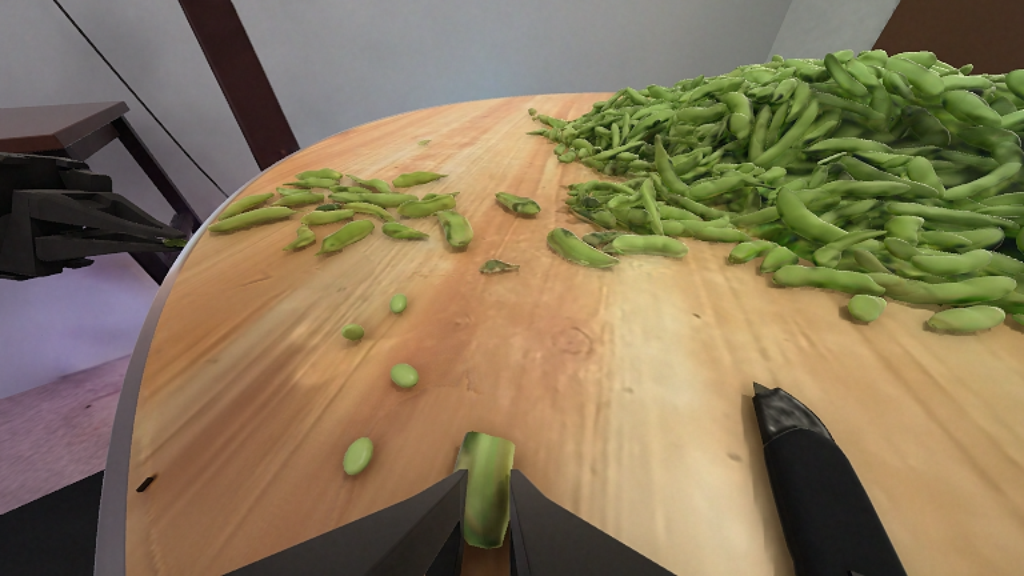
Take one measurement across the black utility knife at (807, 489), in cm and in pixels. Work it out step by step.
Real size ≈ 2.8 cm
Opposite edges: (776, 505), (853, 467)
Apparent size = √((853 - 776)² + (505 - 467)²) = 86 px
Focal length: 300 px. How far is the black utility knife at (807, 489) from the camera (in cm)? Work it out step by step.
Distance from the camera = focal length · real size / apparent size = 300 · 2.8 / 86 = 9.8 cm
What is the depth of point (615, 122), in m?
0.364
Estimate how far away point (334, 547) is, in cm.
4.1
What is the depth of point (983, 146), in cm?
20.2
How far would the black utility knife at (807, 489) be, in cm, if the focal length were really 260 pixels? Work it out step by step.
Distance from the camera = focal length · real size / apparent size = 260 · 2.8 / 86 = 8.5 cm
